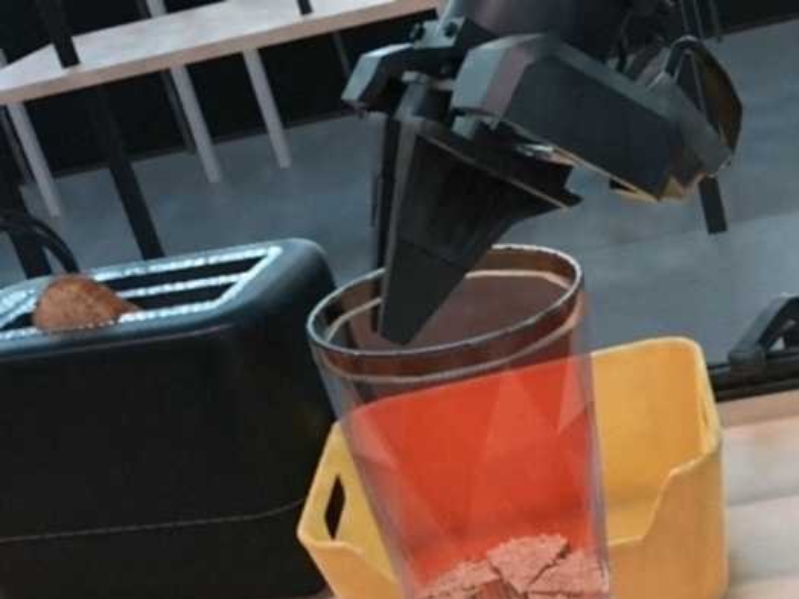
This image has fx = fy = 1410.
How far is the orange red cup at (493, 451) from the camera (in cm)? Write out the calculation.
Physical size: about 7.6 cm
Edges: (359, 479), (598, 431)
Apparent size = sqrt((598 - 359)^2 + (479 - 431)^2) = 244 px
Distance = focal length * physical size / apparent size = 1410 * 7.6 / 244 = 43.9 cm
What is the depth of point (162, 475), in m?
0.700
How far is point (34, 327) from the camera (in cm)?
72.7
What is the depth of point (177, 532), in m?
0.713
